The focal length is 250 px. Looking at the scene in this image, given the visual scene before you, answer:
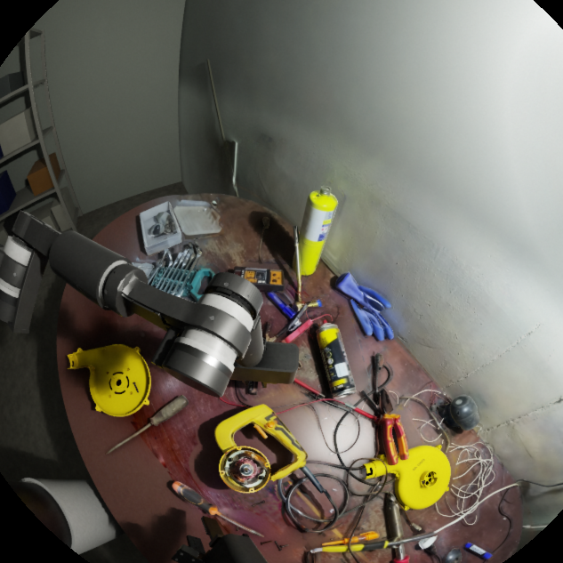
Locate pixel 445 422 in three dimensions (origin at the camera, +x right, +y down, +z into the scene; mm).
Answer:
(395, 355, 447)

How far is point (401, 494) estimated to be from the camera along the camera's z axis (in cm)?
32.8

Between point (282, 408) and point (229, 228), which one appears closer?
point (282, 408)

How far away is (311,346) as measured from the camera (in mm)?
561

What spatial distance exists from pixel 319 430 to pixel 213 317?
395 mm

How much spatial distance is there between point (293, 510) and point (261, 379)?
28.7cm

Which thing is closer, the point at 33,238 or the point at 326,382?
the point at 33,238

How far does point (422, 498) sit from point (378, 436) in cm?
19.0

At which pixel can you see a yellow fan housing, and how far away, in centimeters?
[106,367], 43.0 centimeters

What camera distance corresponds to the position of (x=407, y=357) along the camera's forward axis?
1.839ft

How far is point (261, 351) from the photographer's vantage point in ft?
1.03

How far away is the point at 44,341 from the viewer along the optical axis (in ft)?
3.51

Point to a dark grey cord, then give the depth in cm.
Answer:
(332, 523), 28.4 cm

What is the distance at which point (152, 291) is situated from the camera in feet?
0.68

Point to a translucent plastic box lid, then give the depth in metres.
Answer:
(193,228), 0.738 metres

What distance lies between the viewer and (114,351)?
45.5cm

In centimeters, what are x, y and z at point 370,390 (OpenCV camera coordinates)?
(19.9, 25.0, 50.2)

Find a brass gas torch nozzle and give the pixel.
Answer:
(301, 304)

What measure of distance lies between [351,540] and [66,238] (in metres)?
0.66

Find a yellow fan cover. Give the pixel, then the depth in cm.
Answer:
(427,460), 37.1 cm

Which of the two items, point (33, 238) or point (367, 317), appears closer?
point (33, 238)

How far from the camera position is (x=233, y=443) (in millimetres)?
358
